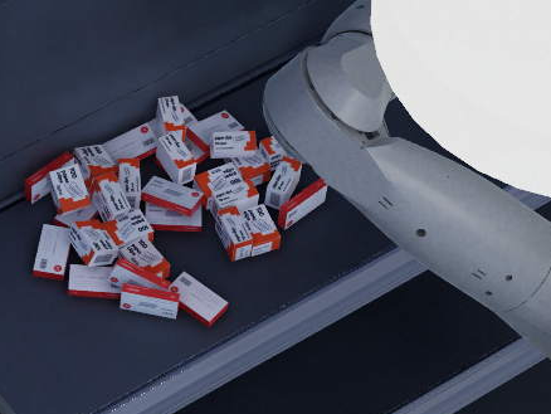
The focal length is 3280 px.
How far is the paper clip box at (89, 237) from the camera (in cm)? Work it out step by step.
Physical size ≈ 6.1 cm
Endpoints: (78, 221), (106, 264)
Size in the image = √((106 - 78)² + (264 - 221)²) = 51 px
Depth = focal length × physical size / size in the image = 3280 × 6.1 / 51 = 392.3 cm
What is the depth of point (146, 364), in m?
3.82
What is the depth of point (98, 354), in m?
3.82
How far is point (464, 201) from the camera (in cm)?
341.2
